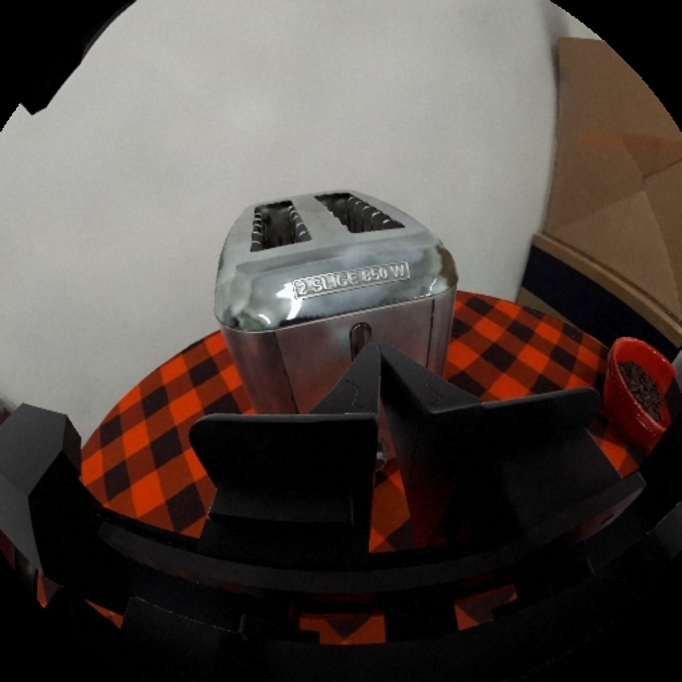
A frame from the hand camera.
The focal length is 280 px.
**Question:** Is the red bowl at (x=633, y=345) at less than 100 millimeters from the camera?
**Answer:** No.

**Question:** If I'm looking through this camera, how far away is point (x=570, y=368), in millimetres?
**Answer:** About 289 millimeters.

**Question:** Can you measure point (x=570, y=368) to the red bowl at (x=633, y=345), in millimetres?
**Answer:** About 110 millimeters.

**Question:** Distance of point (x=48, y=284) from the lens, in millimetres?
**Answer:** About 290 millimeters.

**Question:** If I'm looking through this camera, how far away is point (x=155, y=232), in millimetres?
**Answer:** About 349 millimeters.

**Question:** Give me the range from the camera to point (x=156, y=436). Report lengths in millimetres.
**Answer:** About 262 millimeters.

